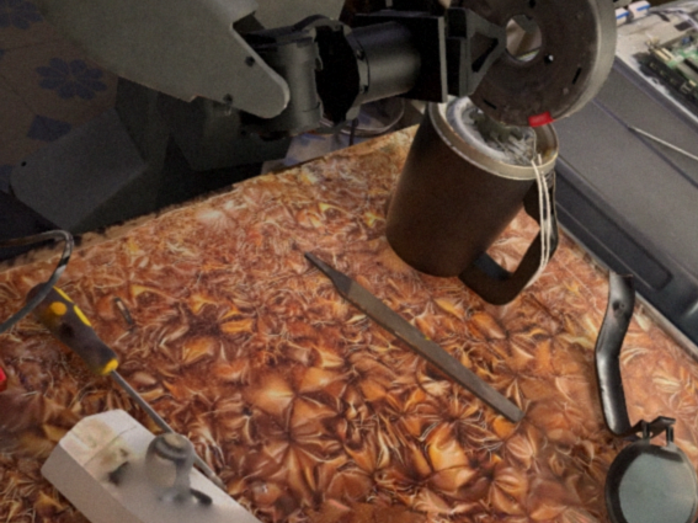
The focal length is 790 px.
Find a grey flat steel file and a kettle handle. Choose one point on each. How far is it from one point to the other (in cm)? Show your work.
Grey flat steel file: at (340, 283), depth: about 87.1 cm
Kettle handle: at (639, 484), depth: about 78.5 cm
Gap in the image plane: about 36.2 cm
Depth gap = 87.1 - 78.5 = 8.6 cm
Distance = sqrt(gap in the image plane^2 + depth gap^2) = sqrt(36.2^2 + 8.6^2) = 37.2 cm
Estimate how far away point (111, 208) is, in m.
1.448
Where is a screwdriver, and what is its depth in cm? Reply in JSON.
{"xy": [86, 347], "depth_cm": 69.2}
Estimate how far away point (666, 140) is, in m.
1.239
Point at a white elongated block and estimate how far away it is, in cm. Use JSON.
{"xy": [170, 519], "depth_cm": 61.7}
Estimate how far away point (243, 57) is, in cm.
52.7
